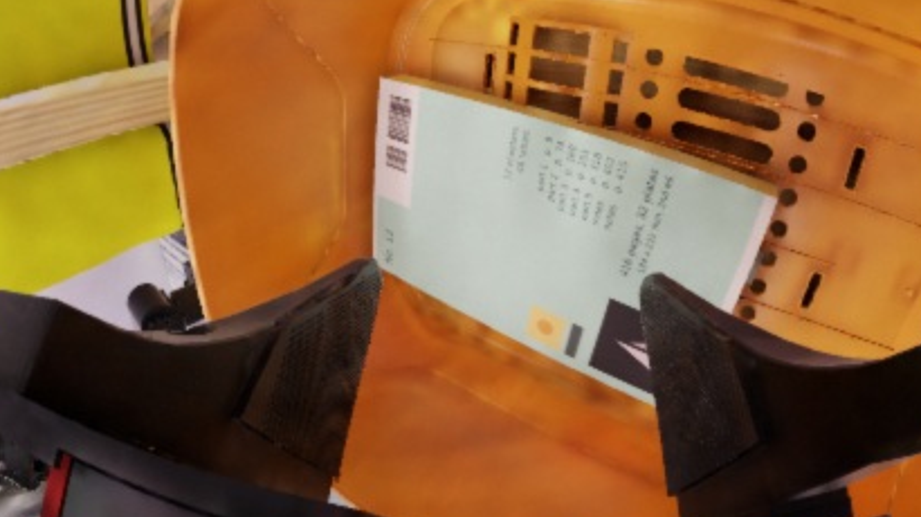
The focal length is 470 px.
Operator: How far does the arm still need to advance before the fingertips are even with the point at (582, 219)?
Robot: 6.5cm
Operator: How far does the arm still need to advance before the fingertips are even with the point at (207, 28)?
Robot: 9.7cm
Operator: Does the point at (207, 28) appear on the left or right relative to the tool tip?
Robot: Left
Operator: Could you tell me how far to the left or right the point at (582, 219) is from the fingers?
Robot: Right: 3.2cm
